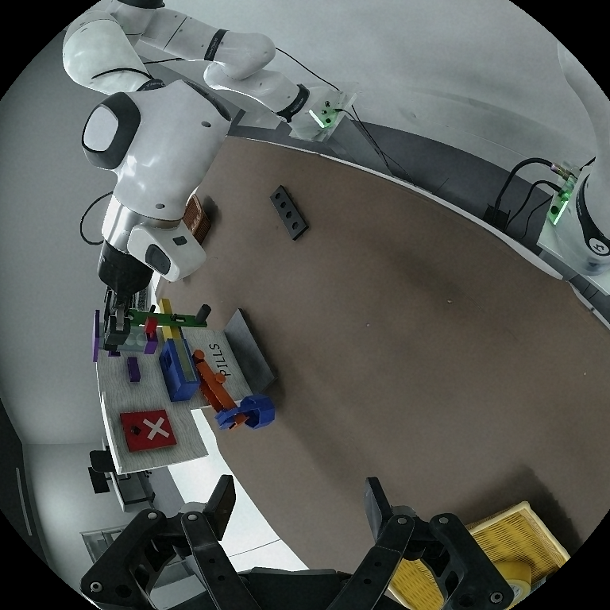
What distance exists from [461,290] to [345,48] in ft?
3.602

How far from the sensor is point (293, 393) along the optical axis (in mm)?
488

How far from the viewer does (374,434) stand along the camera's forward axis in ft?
1.211

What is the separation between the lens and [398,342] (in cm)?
37.1

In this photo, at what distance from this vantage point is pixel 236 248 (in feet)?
2.176

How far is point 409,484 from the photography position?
12.23 inches

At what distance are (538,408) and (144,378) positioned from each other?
24.79 inches

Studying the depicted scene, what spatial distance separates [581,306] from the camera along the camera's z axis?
18.6cm

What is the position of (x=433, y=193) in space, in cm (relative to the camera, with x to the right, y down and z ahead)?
(61.2, -53.2, 101.8)

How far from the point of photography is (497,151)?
2.370 ft

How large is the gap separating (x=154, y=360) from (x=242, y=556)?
2.625 feet

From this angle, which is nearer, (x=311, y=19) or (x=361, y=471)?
(x=361, y=471)

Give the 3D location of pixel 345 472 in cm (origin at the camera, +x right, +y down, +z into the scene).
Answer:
(7.5, 30.5, 38.7)

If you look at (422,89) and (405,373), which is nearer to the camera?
(405,373)

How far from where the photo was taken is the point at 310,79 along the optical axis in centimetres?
105.3

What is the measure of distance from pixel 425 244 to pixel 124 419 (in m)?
0.545
